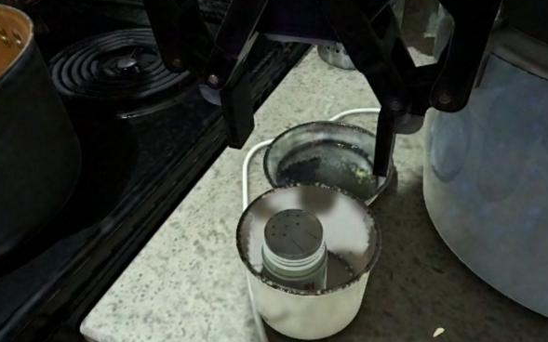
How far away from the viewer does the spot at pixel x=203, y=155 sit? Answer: Somewhere near 49.9 centimetres.
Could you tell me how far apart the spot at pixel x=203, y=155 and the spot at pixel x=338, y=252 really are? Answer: approx 18.9 centimetres
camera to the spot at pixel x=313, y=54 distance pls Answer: Its depth is about 67.7 centimetres.
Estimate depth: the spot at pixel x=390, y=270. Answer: It's 39.6 centimetres away.
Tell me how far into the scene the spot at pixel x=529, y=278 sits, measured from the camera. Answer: Looks like 32.9 centimetres.
